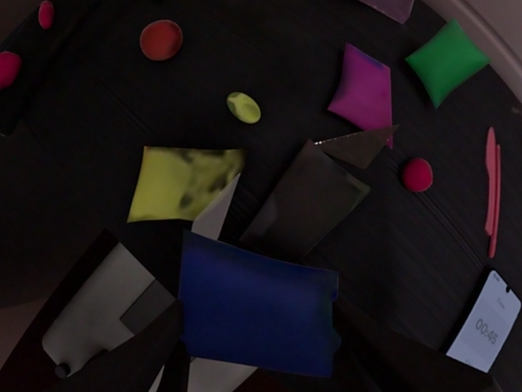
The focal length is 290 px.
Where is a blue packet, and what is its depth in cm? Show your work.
Location: (221, 326)
Endpoints: (180, 266), (338, 280)
Apparent size = √((338 - 180)² + (280 - 266)²) = 159 px
Physical size ≈ 5.7 cm
Distance = focal length · physical size / apparent size = 290 · 5.7 / 159 = 10.4 cm
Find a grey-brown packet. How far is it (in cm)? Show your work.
Location: (288, 225)
Endpoints: (291, 163), (355, 207)
Apparent size = √((355 - 291)² + (207 - 163)²) = 78 px
Physical size ≈ 4.9 cm
Distance = focal length · physical size / apparent size = 290 · 4.9 / 78 = 18.2 cm
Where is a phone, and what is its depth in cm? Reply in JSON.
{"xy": [474, 326], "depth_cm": 18.3}
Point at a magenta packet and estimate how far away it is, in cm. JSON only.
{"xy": [363, 102], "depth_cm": 18.3}
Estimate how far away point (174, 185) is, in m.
0.170
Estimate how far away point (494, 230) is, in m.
0.198
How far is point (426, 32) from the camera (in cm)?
22.5
